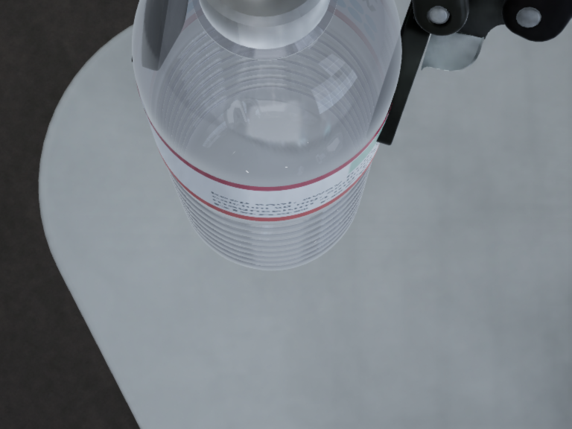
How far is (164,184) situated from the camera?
481 millimetres

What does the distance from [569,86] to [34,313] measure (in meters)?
0.822

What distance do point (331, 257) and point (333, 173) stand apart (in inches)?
7.90

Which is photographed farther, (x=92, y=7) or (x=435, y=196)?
(x=92, y=7)

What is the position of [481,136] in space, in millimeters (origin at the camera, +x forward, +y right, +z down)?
(491, 81, -32)

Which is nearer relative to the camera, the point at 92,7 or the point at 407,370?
the point at 407,370

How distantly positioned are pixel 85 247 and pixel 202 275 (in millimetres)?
49

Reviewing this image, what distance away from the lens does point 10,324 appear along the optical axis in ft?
3.963

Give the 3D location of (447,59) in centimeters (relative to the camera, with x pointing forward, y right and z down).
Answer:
(27.3, 3.7, -3.6)

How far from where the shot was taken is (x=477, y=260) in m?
0.480

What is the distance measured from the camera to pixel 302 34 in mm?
233

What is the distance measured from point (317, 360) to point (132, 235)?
0.294 ft

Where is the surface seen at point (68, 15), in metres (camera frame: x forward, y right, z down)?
(1.278, -0.235, -0.215)

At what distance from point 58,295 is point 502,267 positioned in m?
0.806

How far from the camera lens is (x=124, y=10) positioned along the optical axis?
50.44 inches

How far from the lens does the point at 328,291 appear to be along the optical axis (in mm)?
475

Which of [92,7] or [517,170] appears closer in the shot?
[517,170]

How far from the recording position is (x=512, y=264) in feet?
1.576

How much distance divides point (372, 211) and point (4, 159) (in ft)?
2.726

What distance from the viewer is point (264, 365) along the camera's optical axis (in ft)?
1.536

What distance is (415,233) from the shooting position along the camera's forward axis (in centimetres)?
48.1
